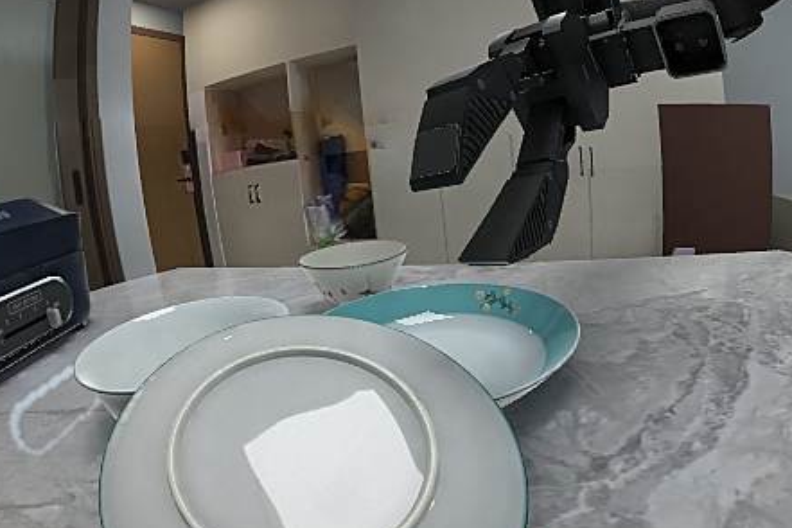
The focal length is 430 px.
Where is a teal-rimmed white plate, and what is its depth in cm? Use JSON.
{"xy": [218, 500], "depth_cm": 12.1}
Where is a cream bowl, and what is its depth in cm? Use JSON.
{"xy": [370, 264], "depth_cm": 38.0}
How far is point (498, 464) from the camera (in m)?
0.157
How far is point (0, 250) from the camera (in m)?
0.283
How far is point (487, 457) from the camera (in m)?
0.159
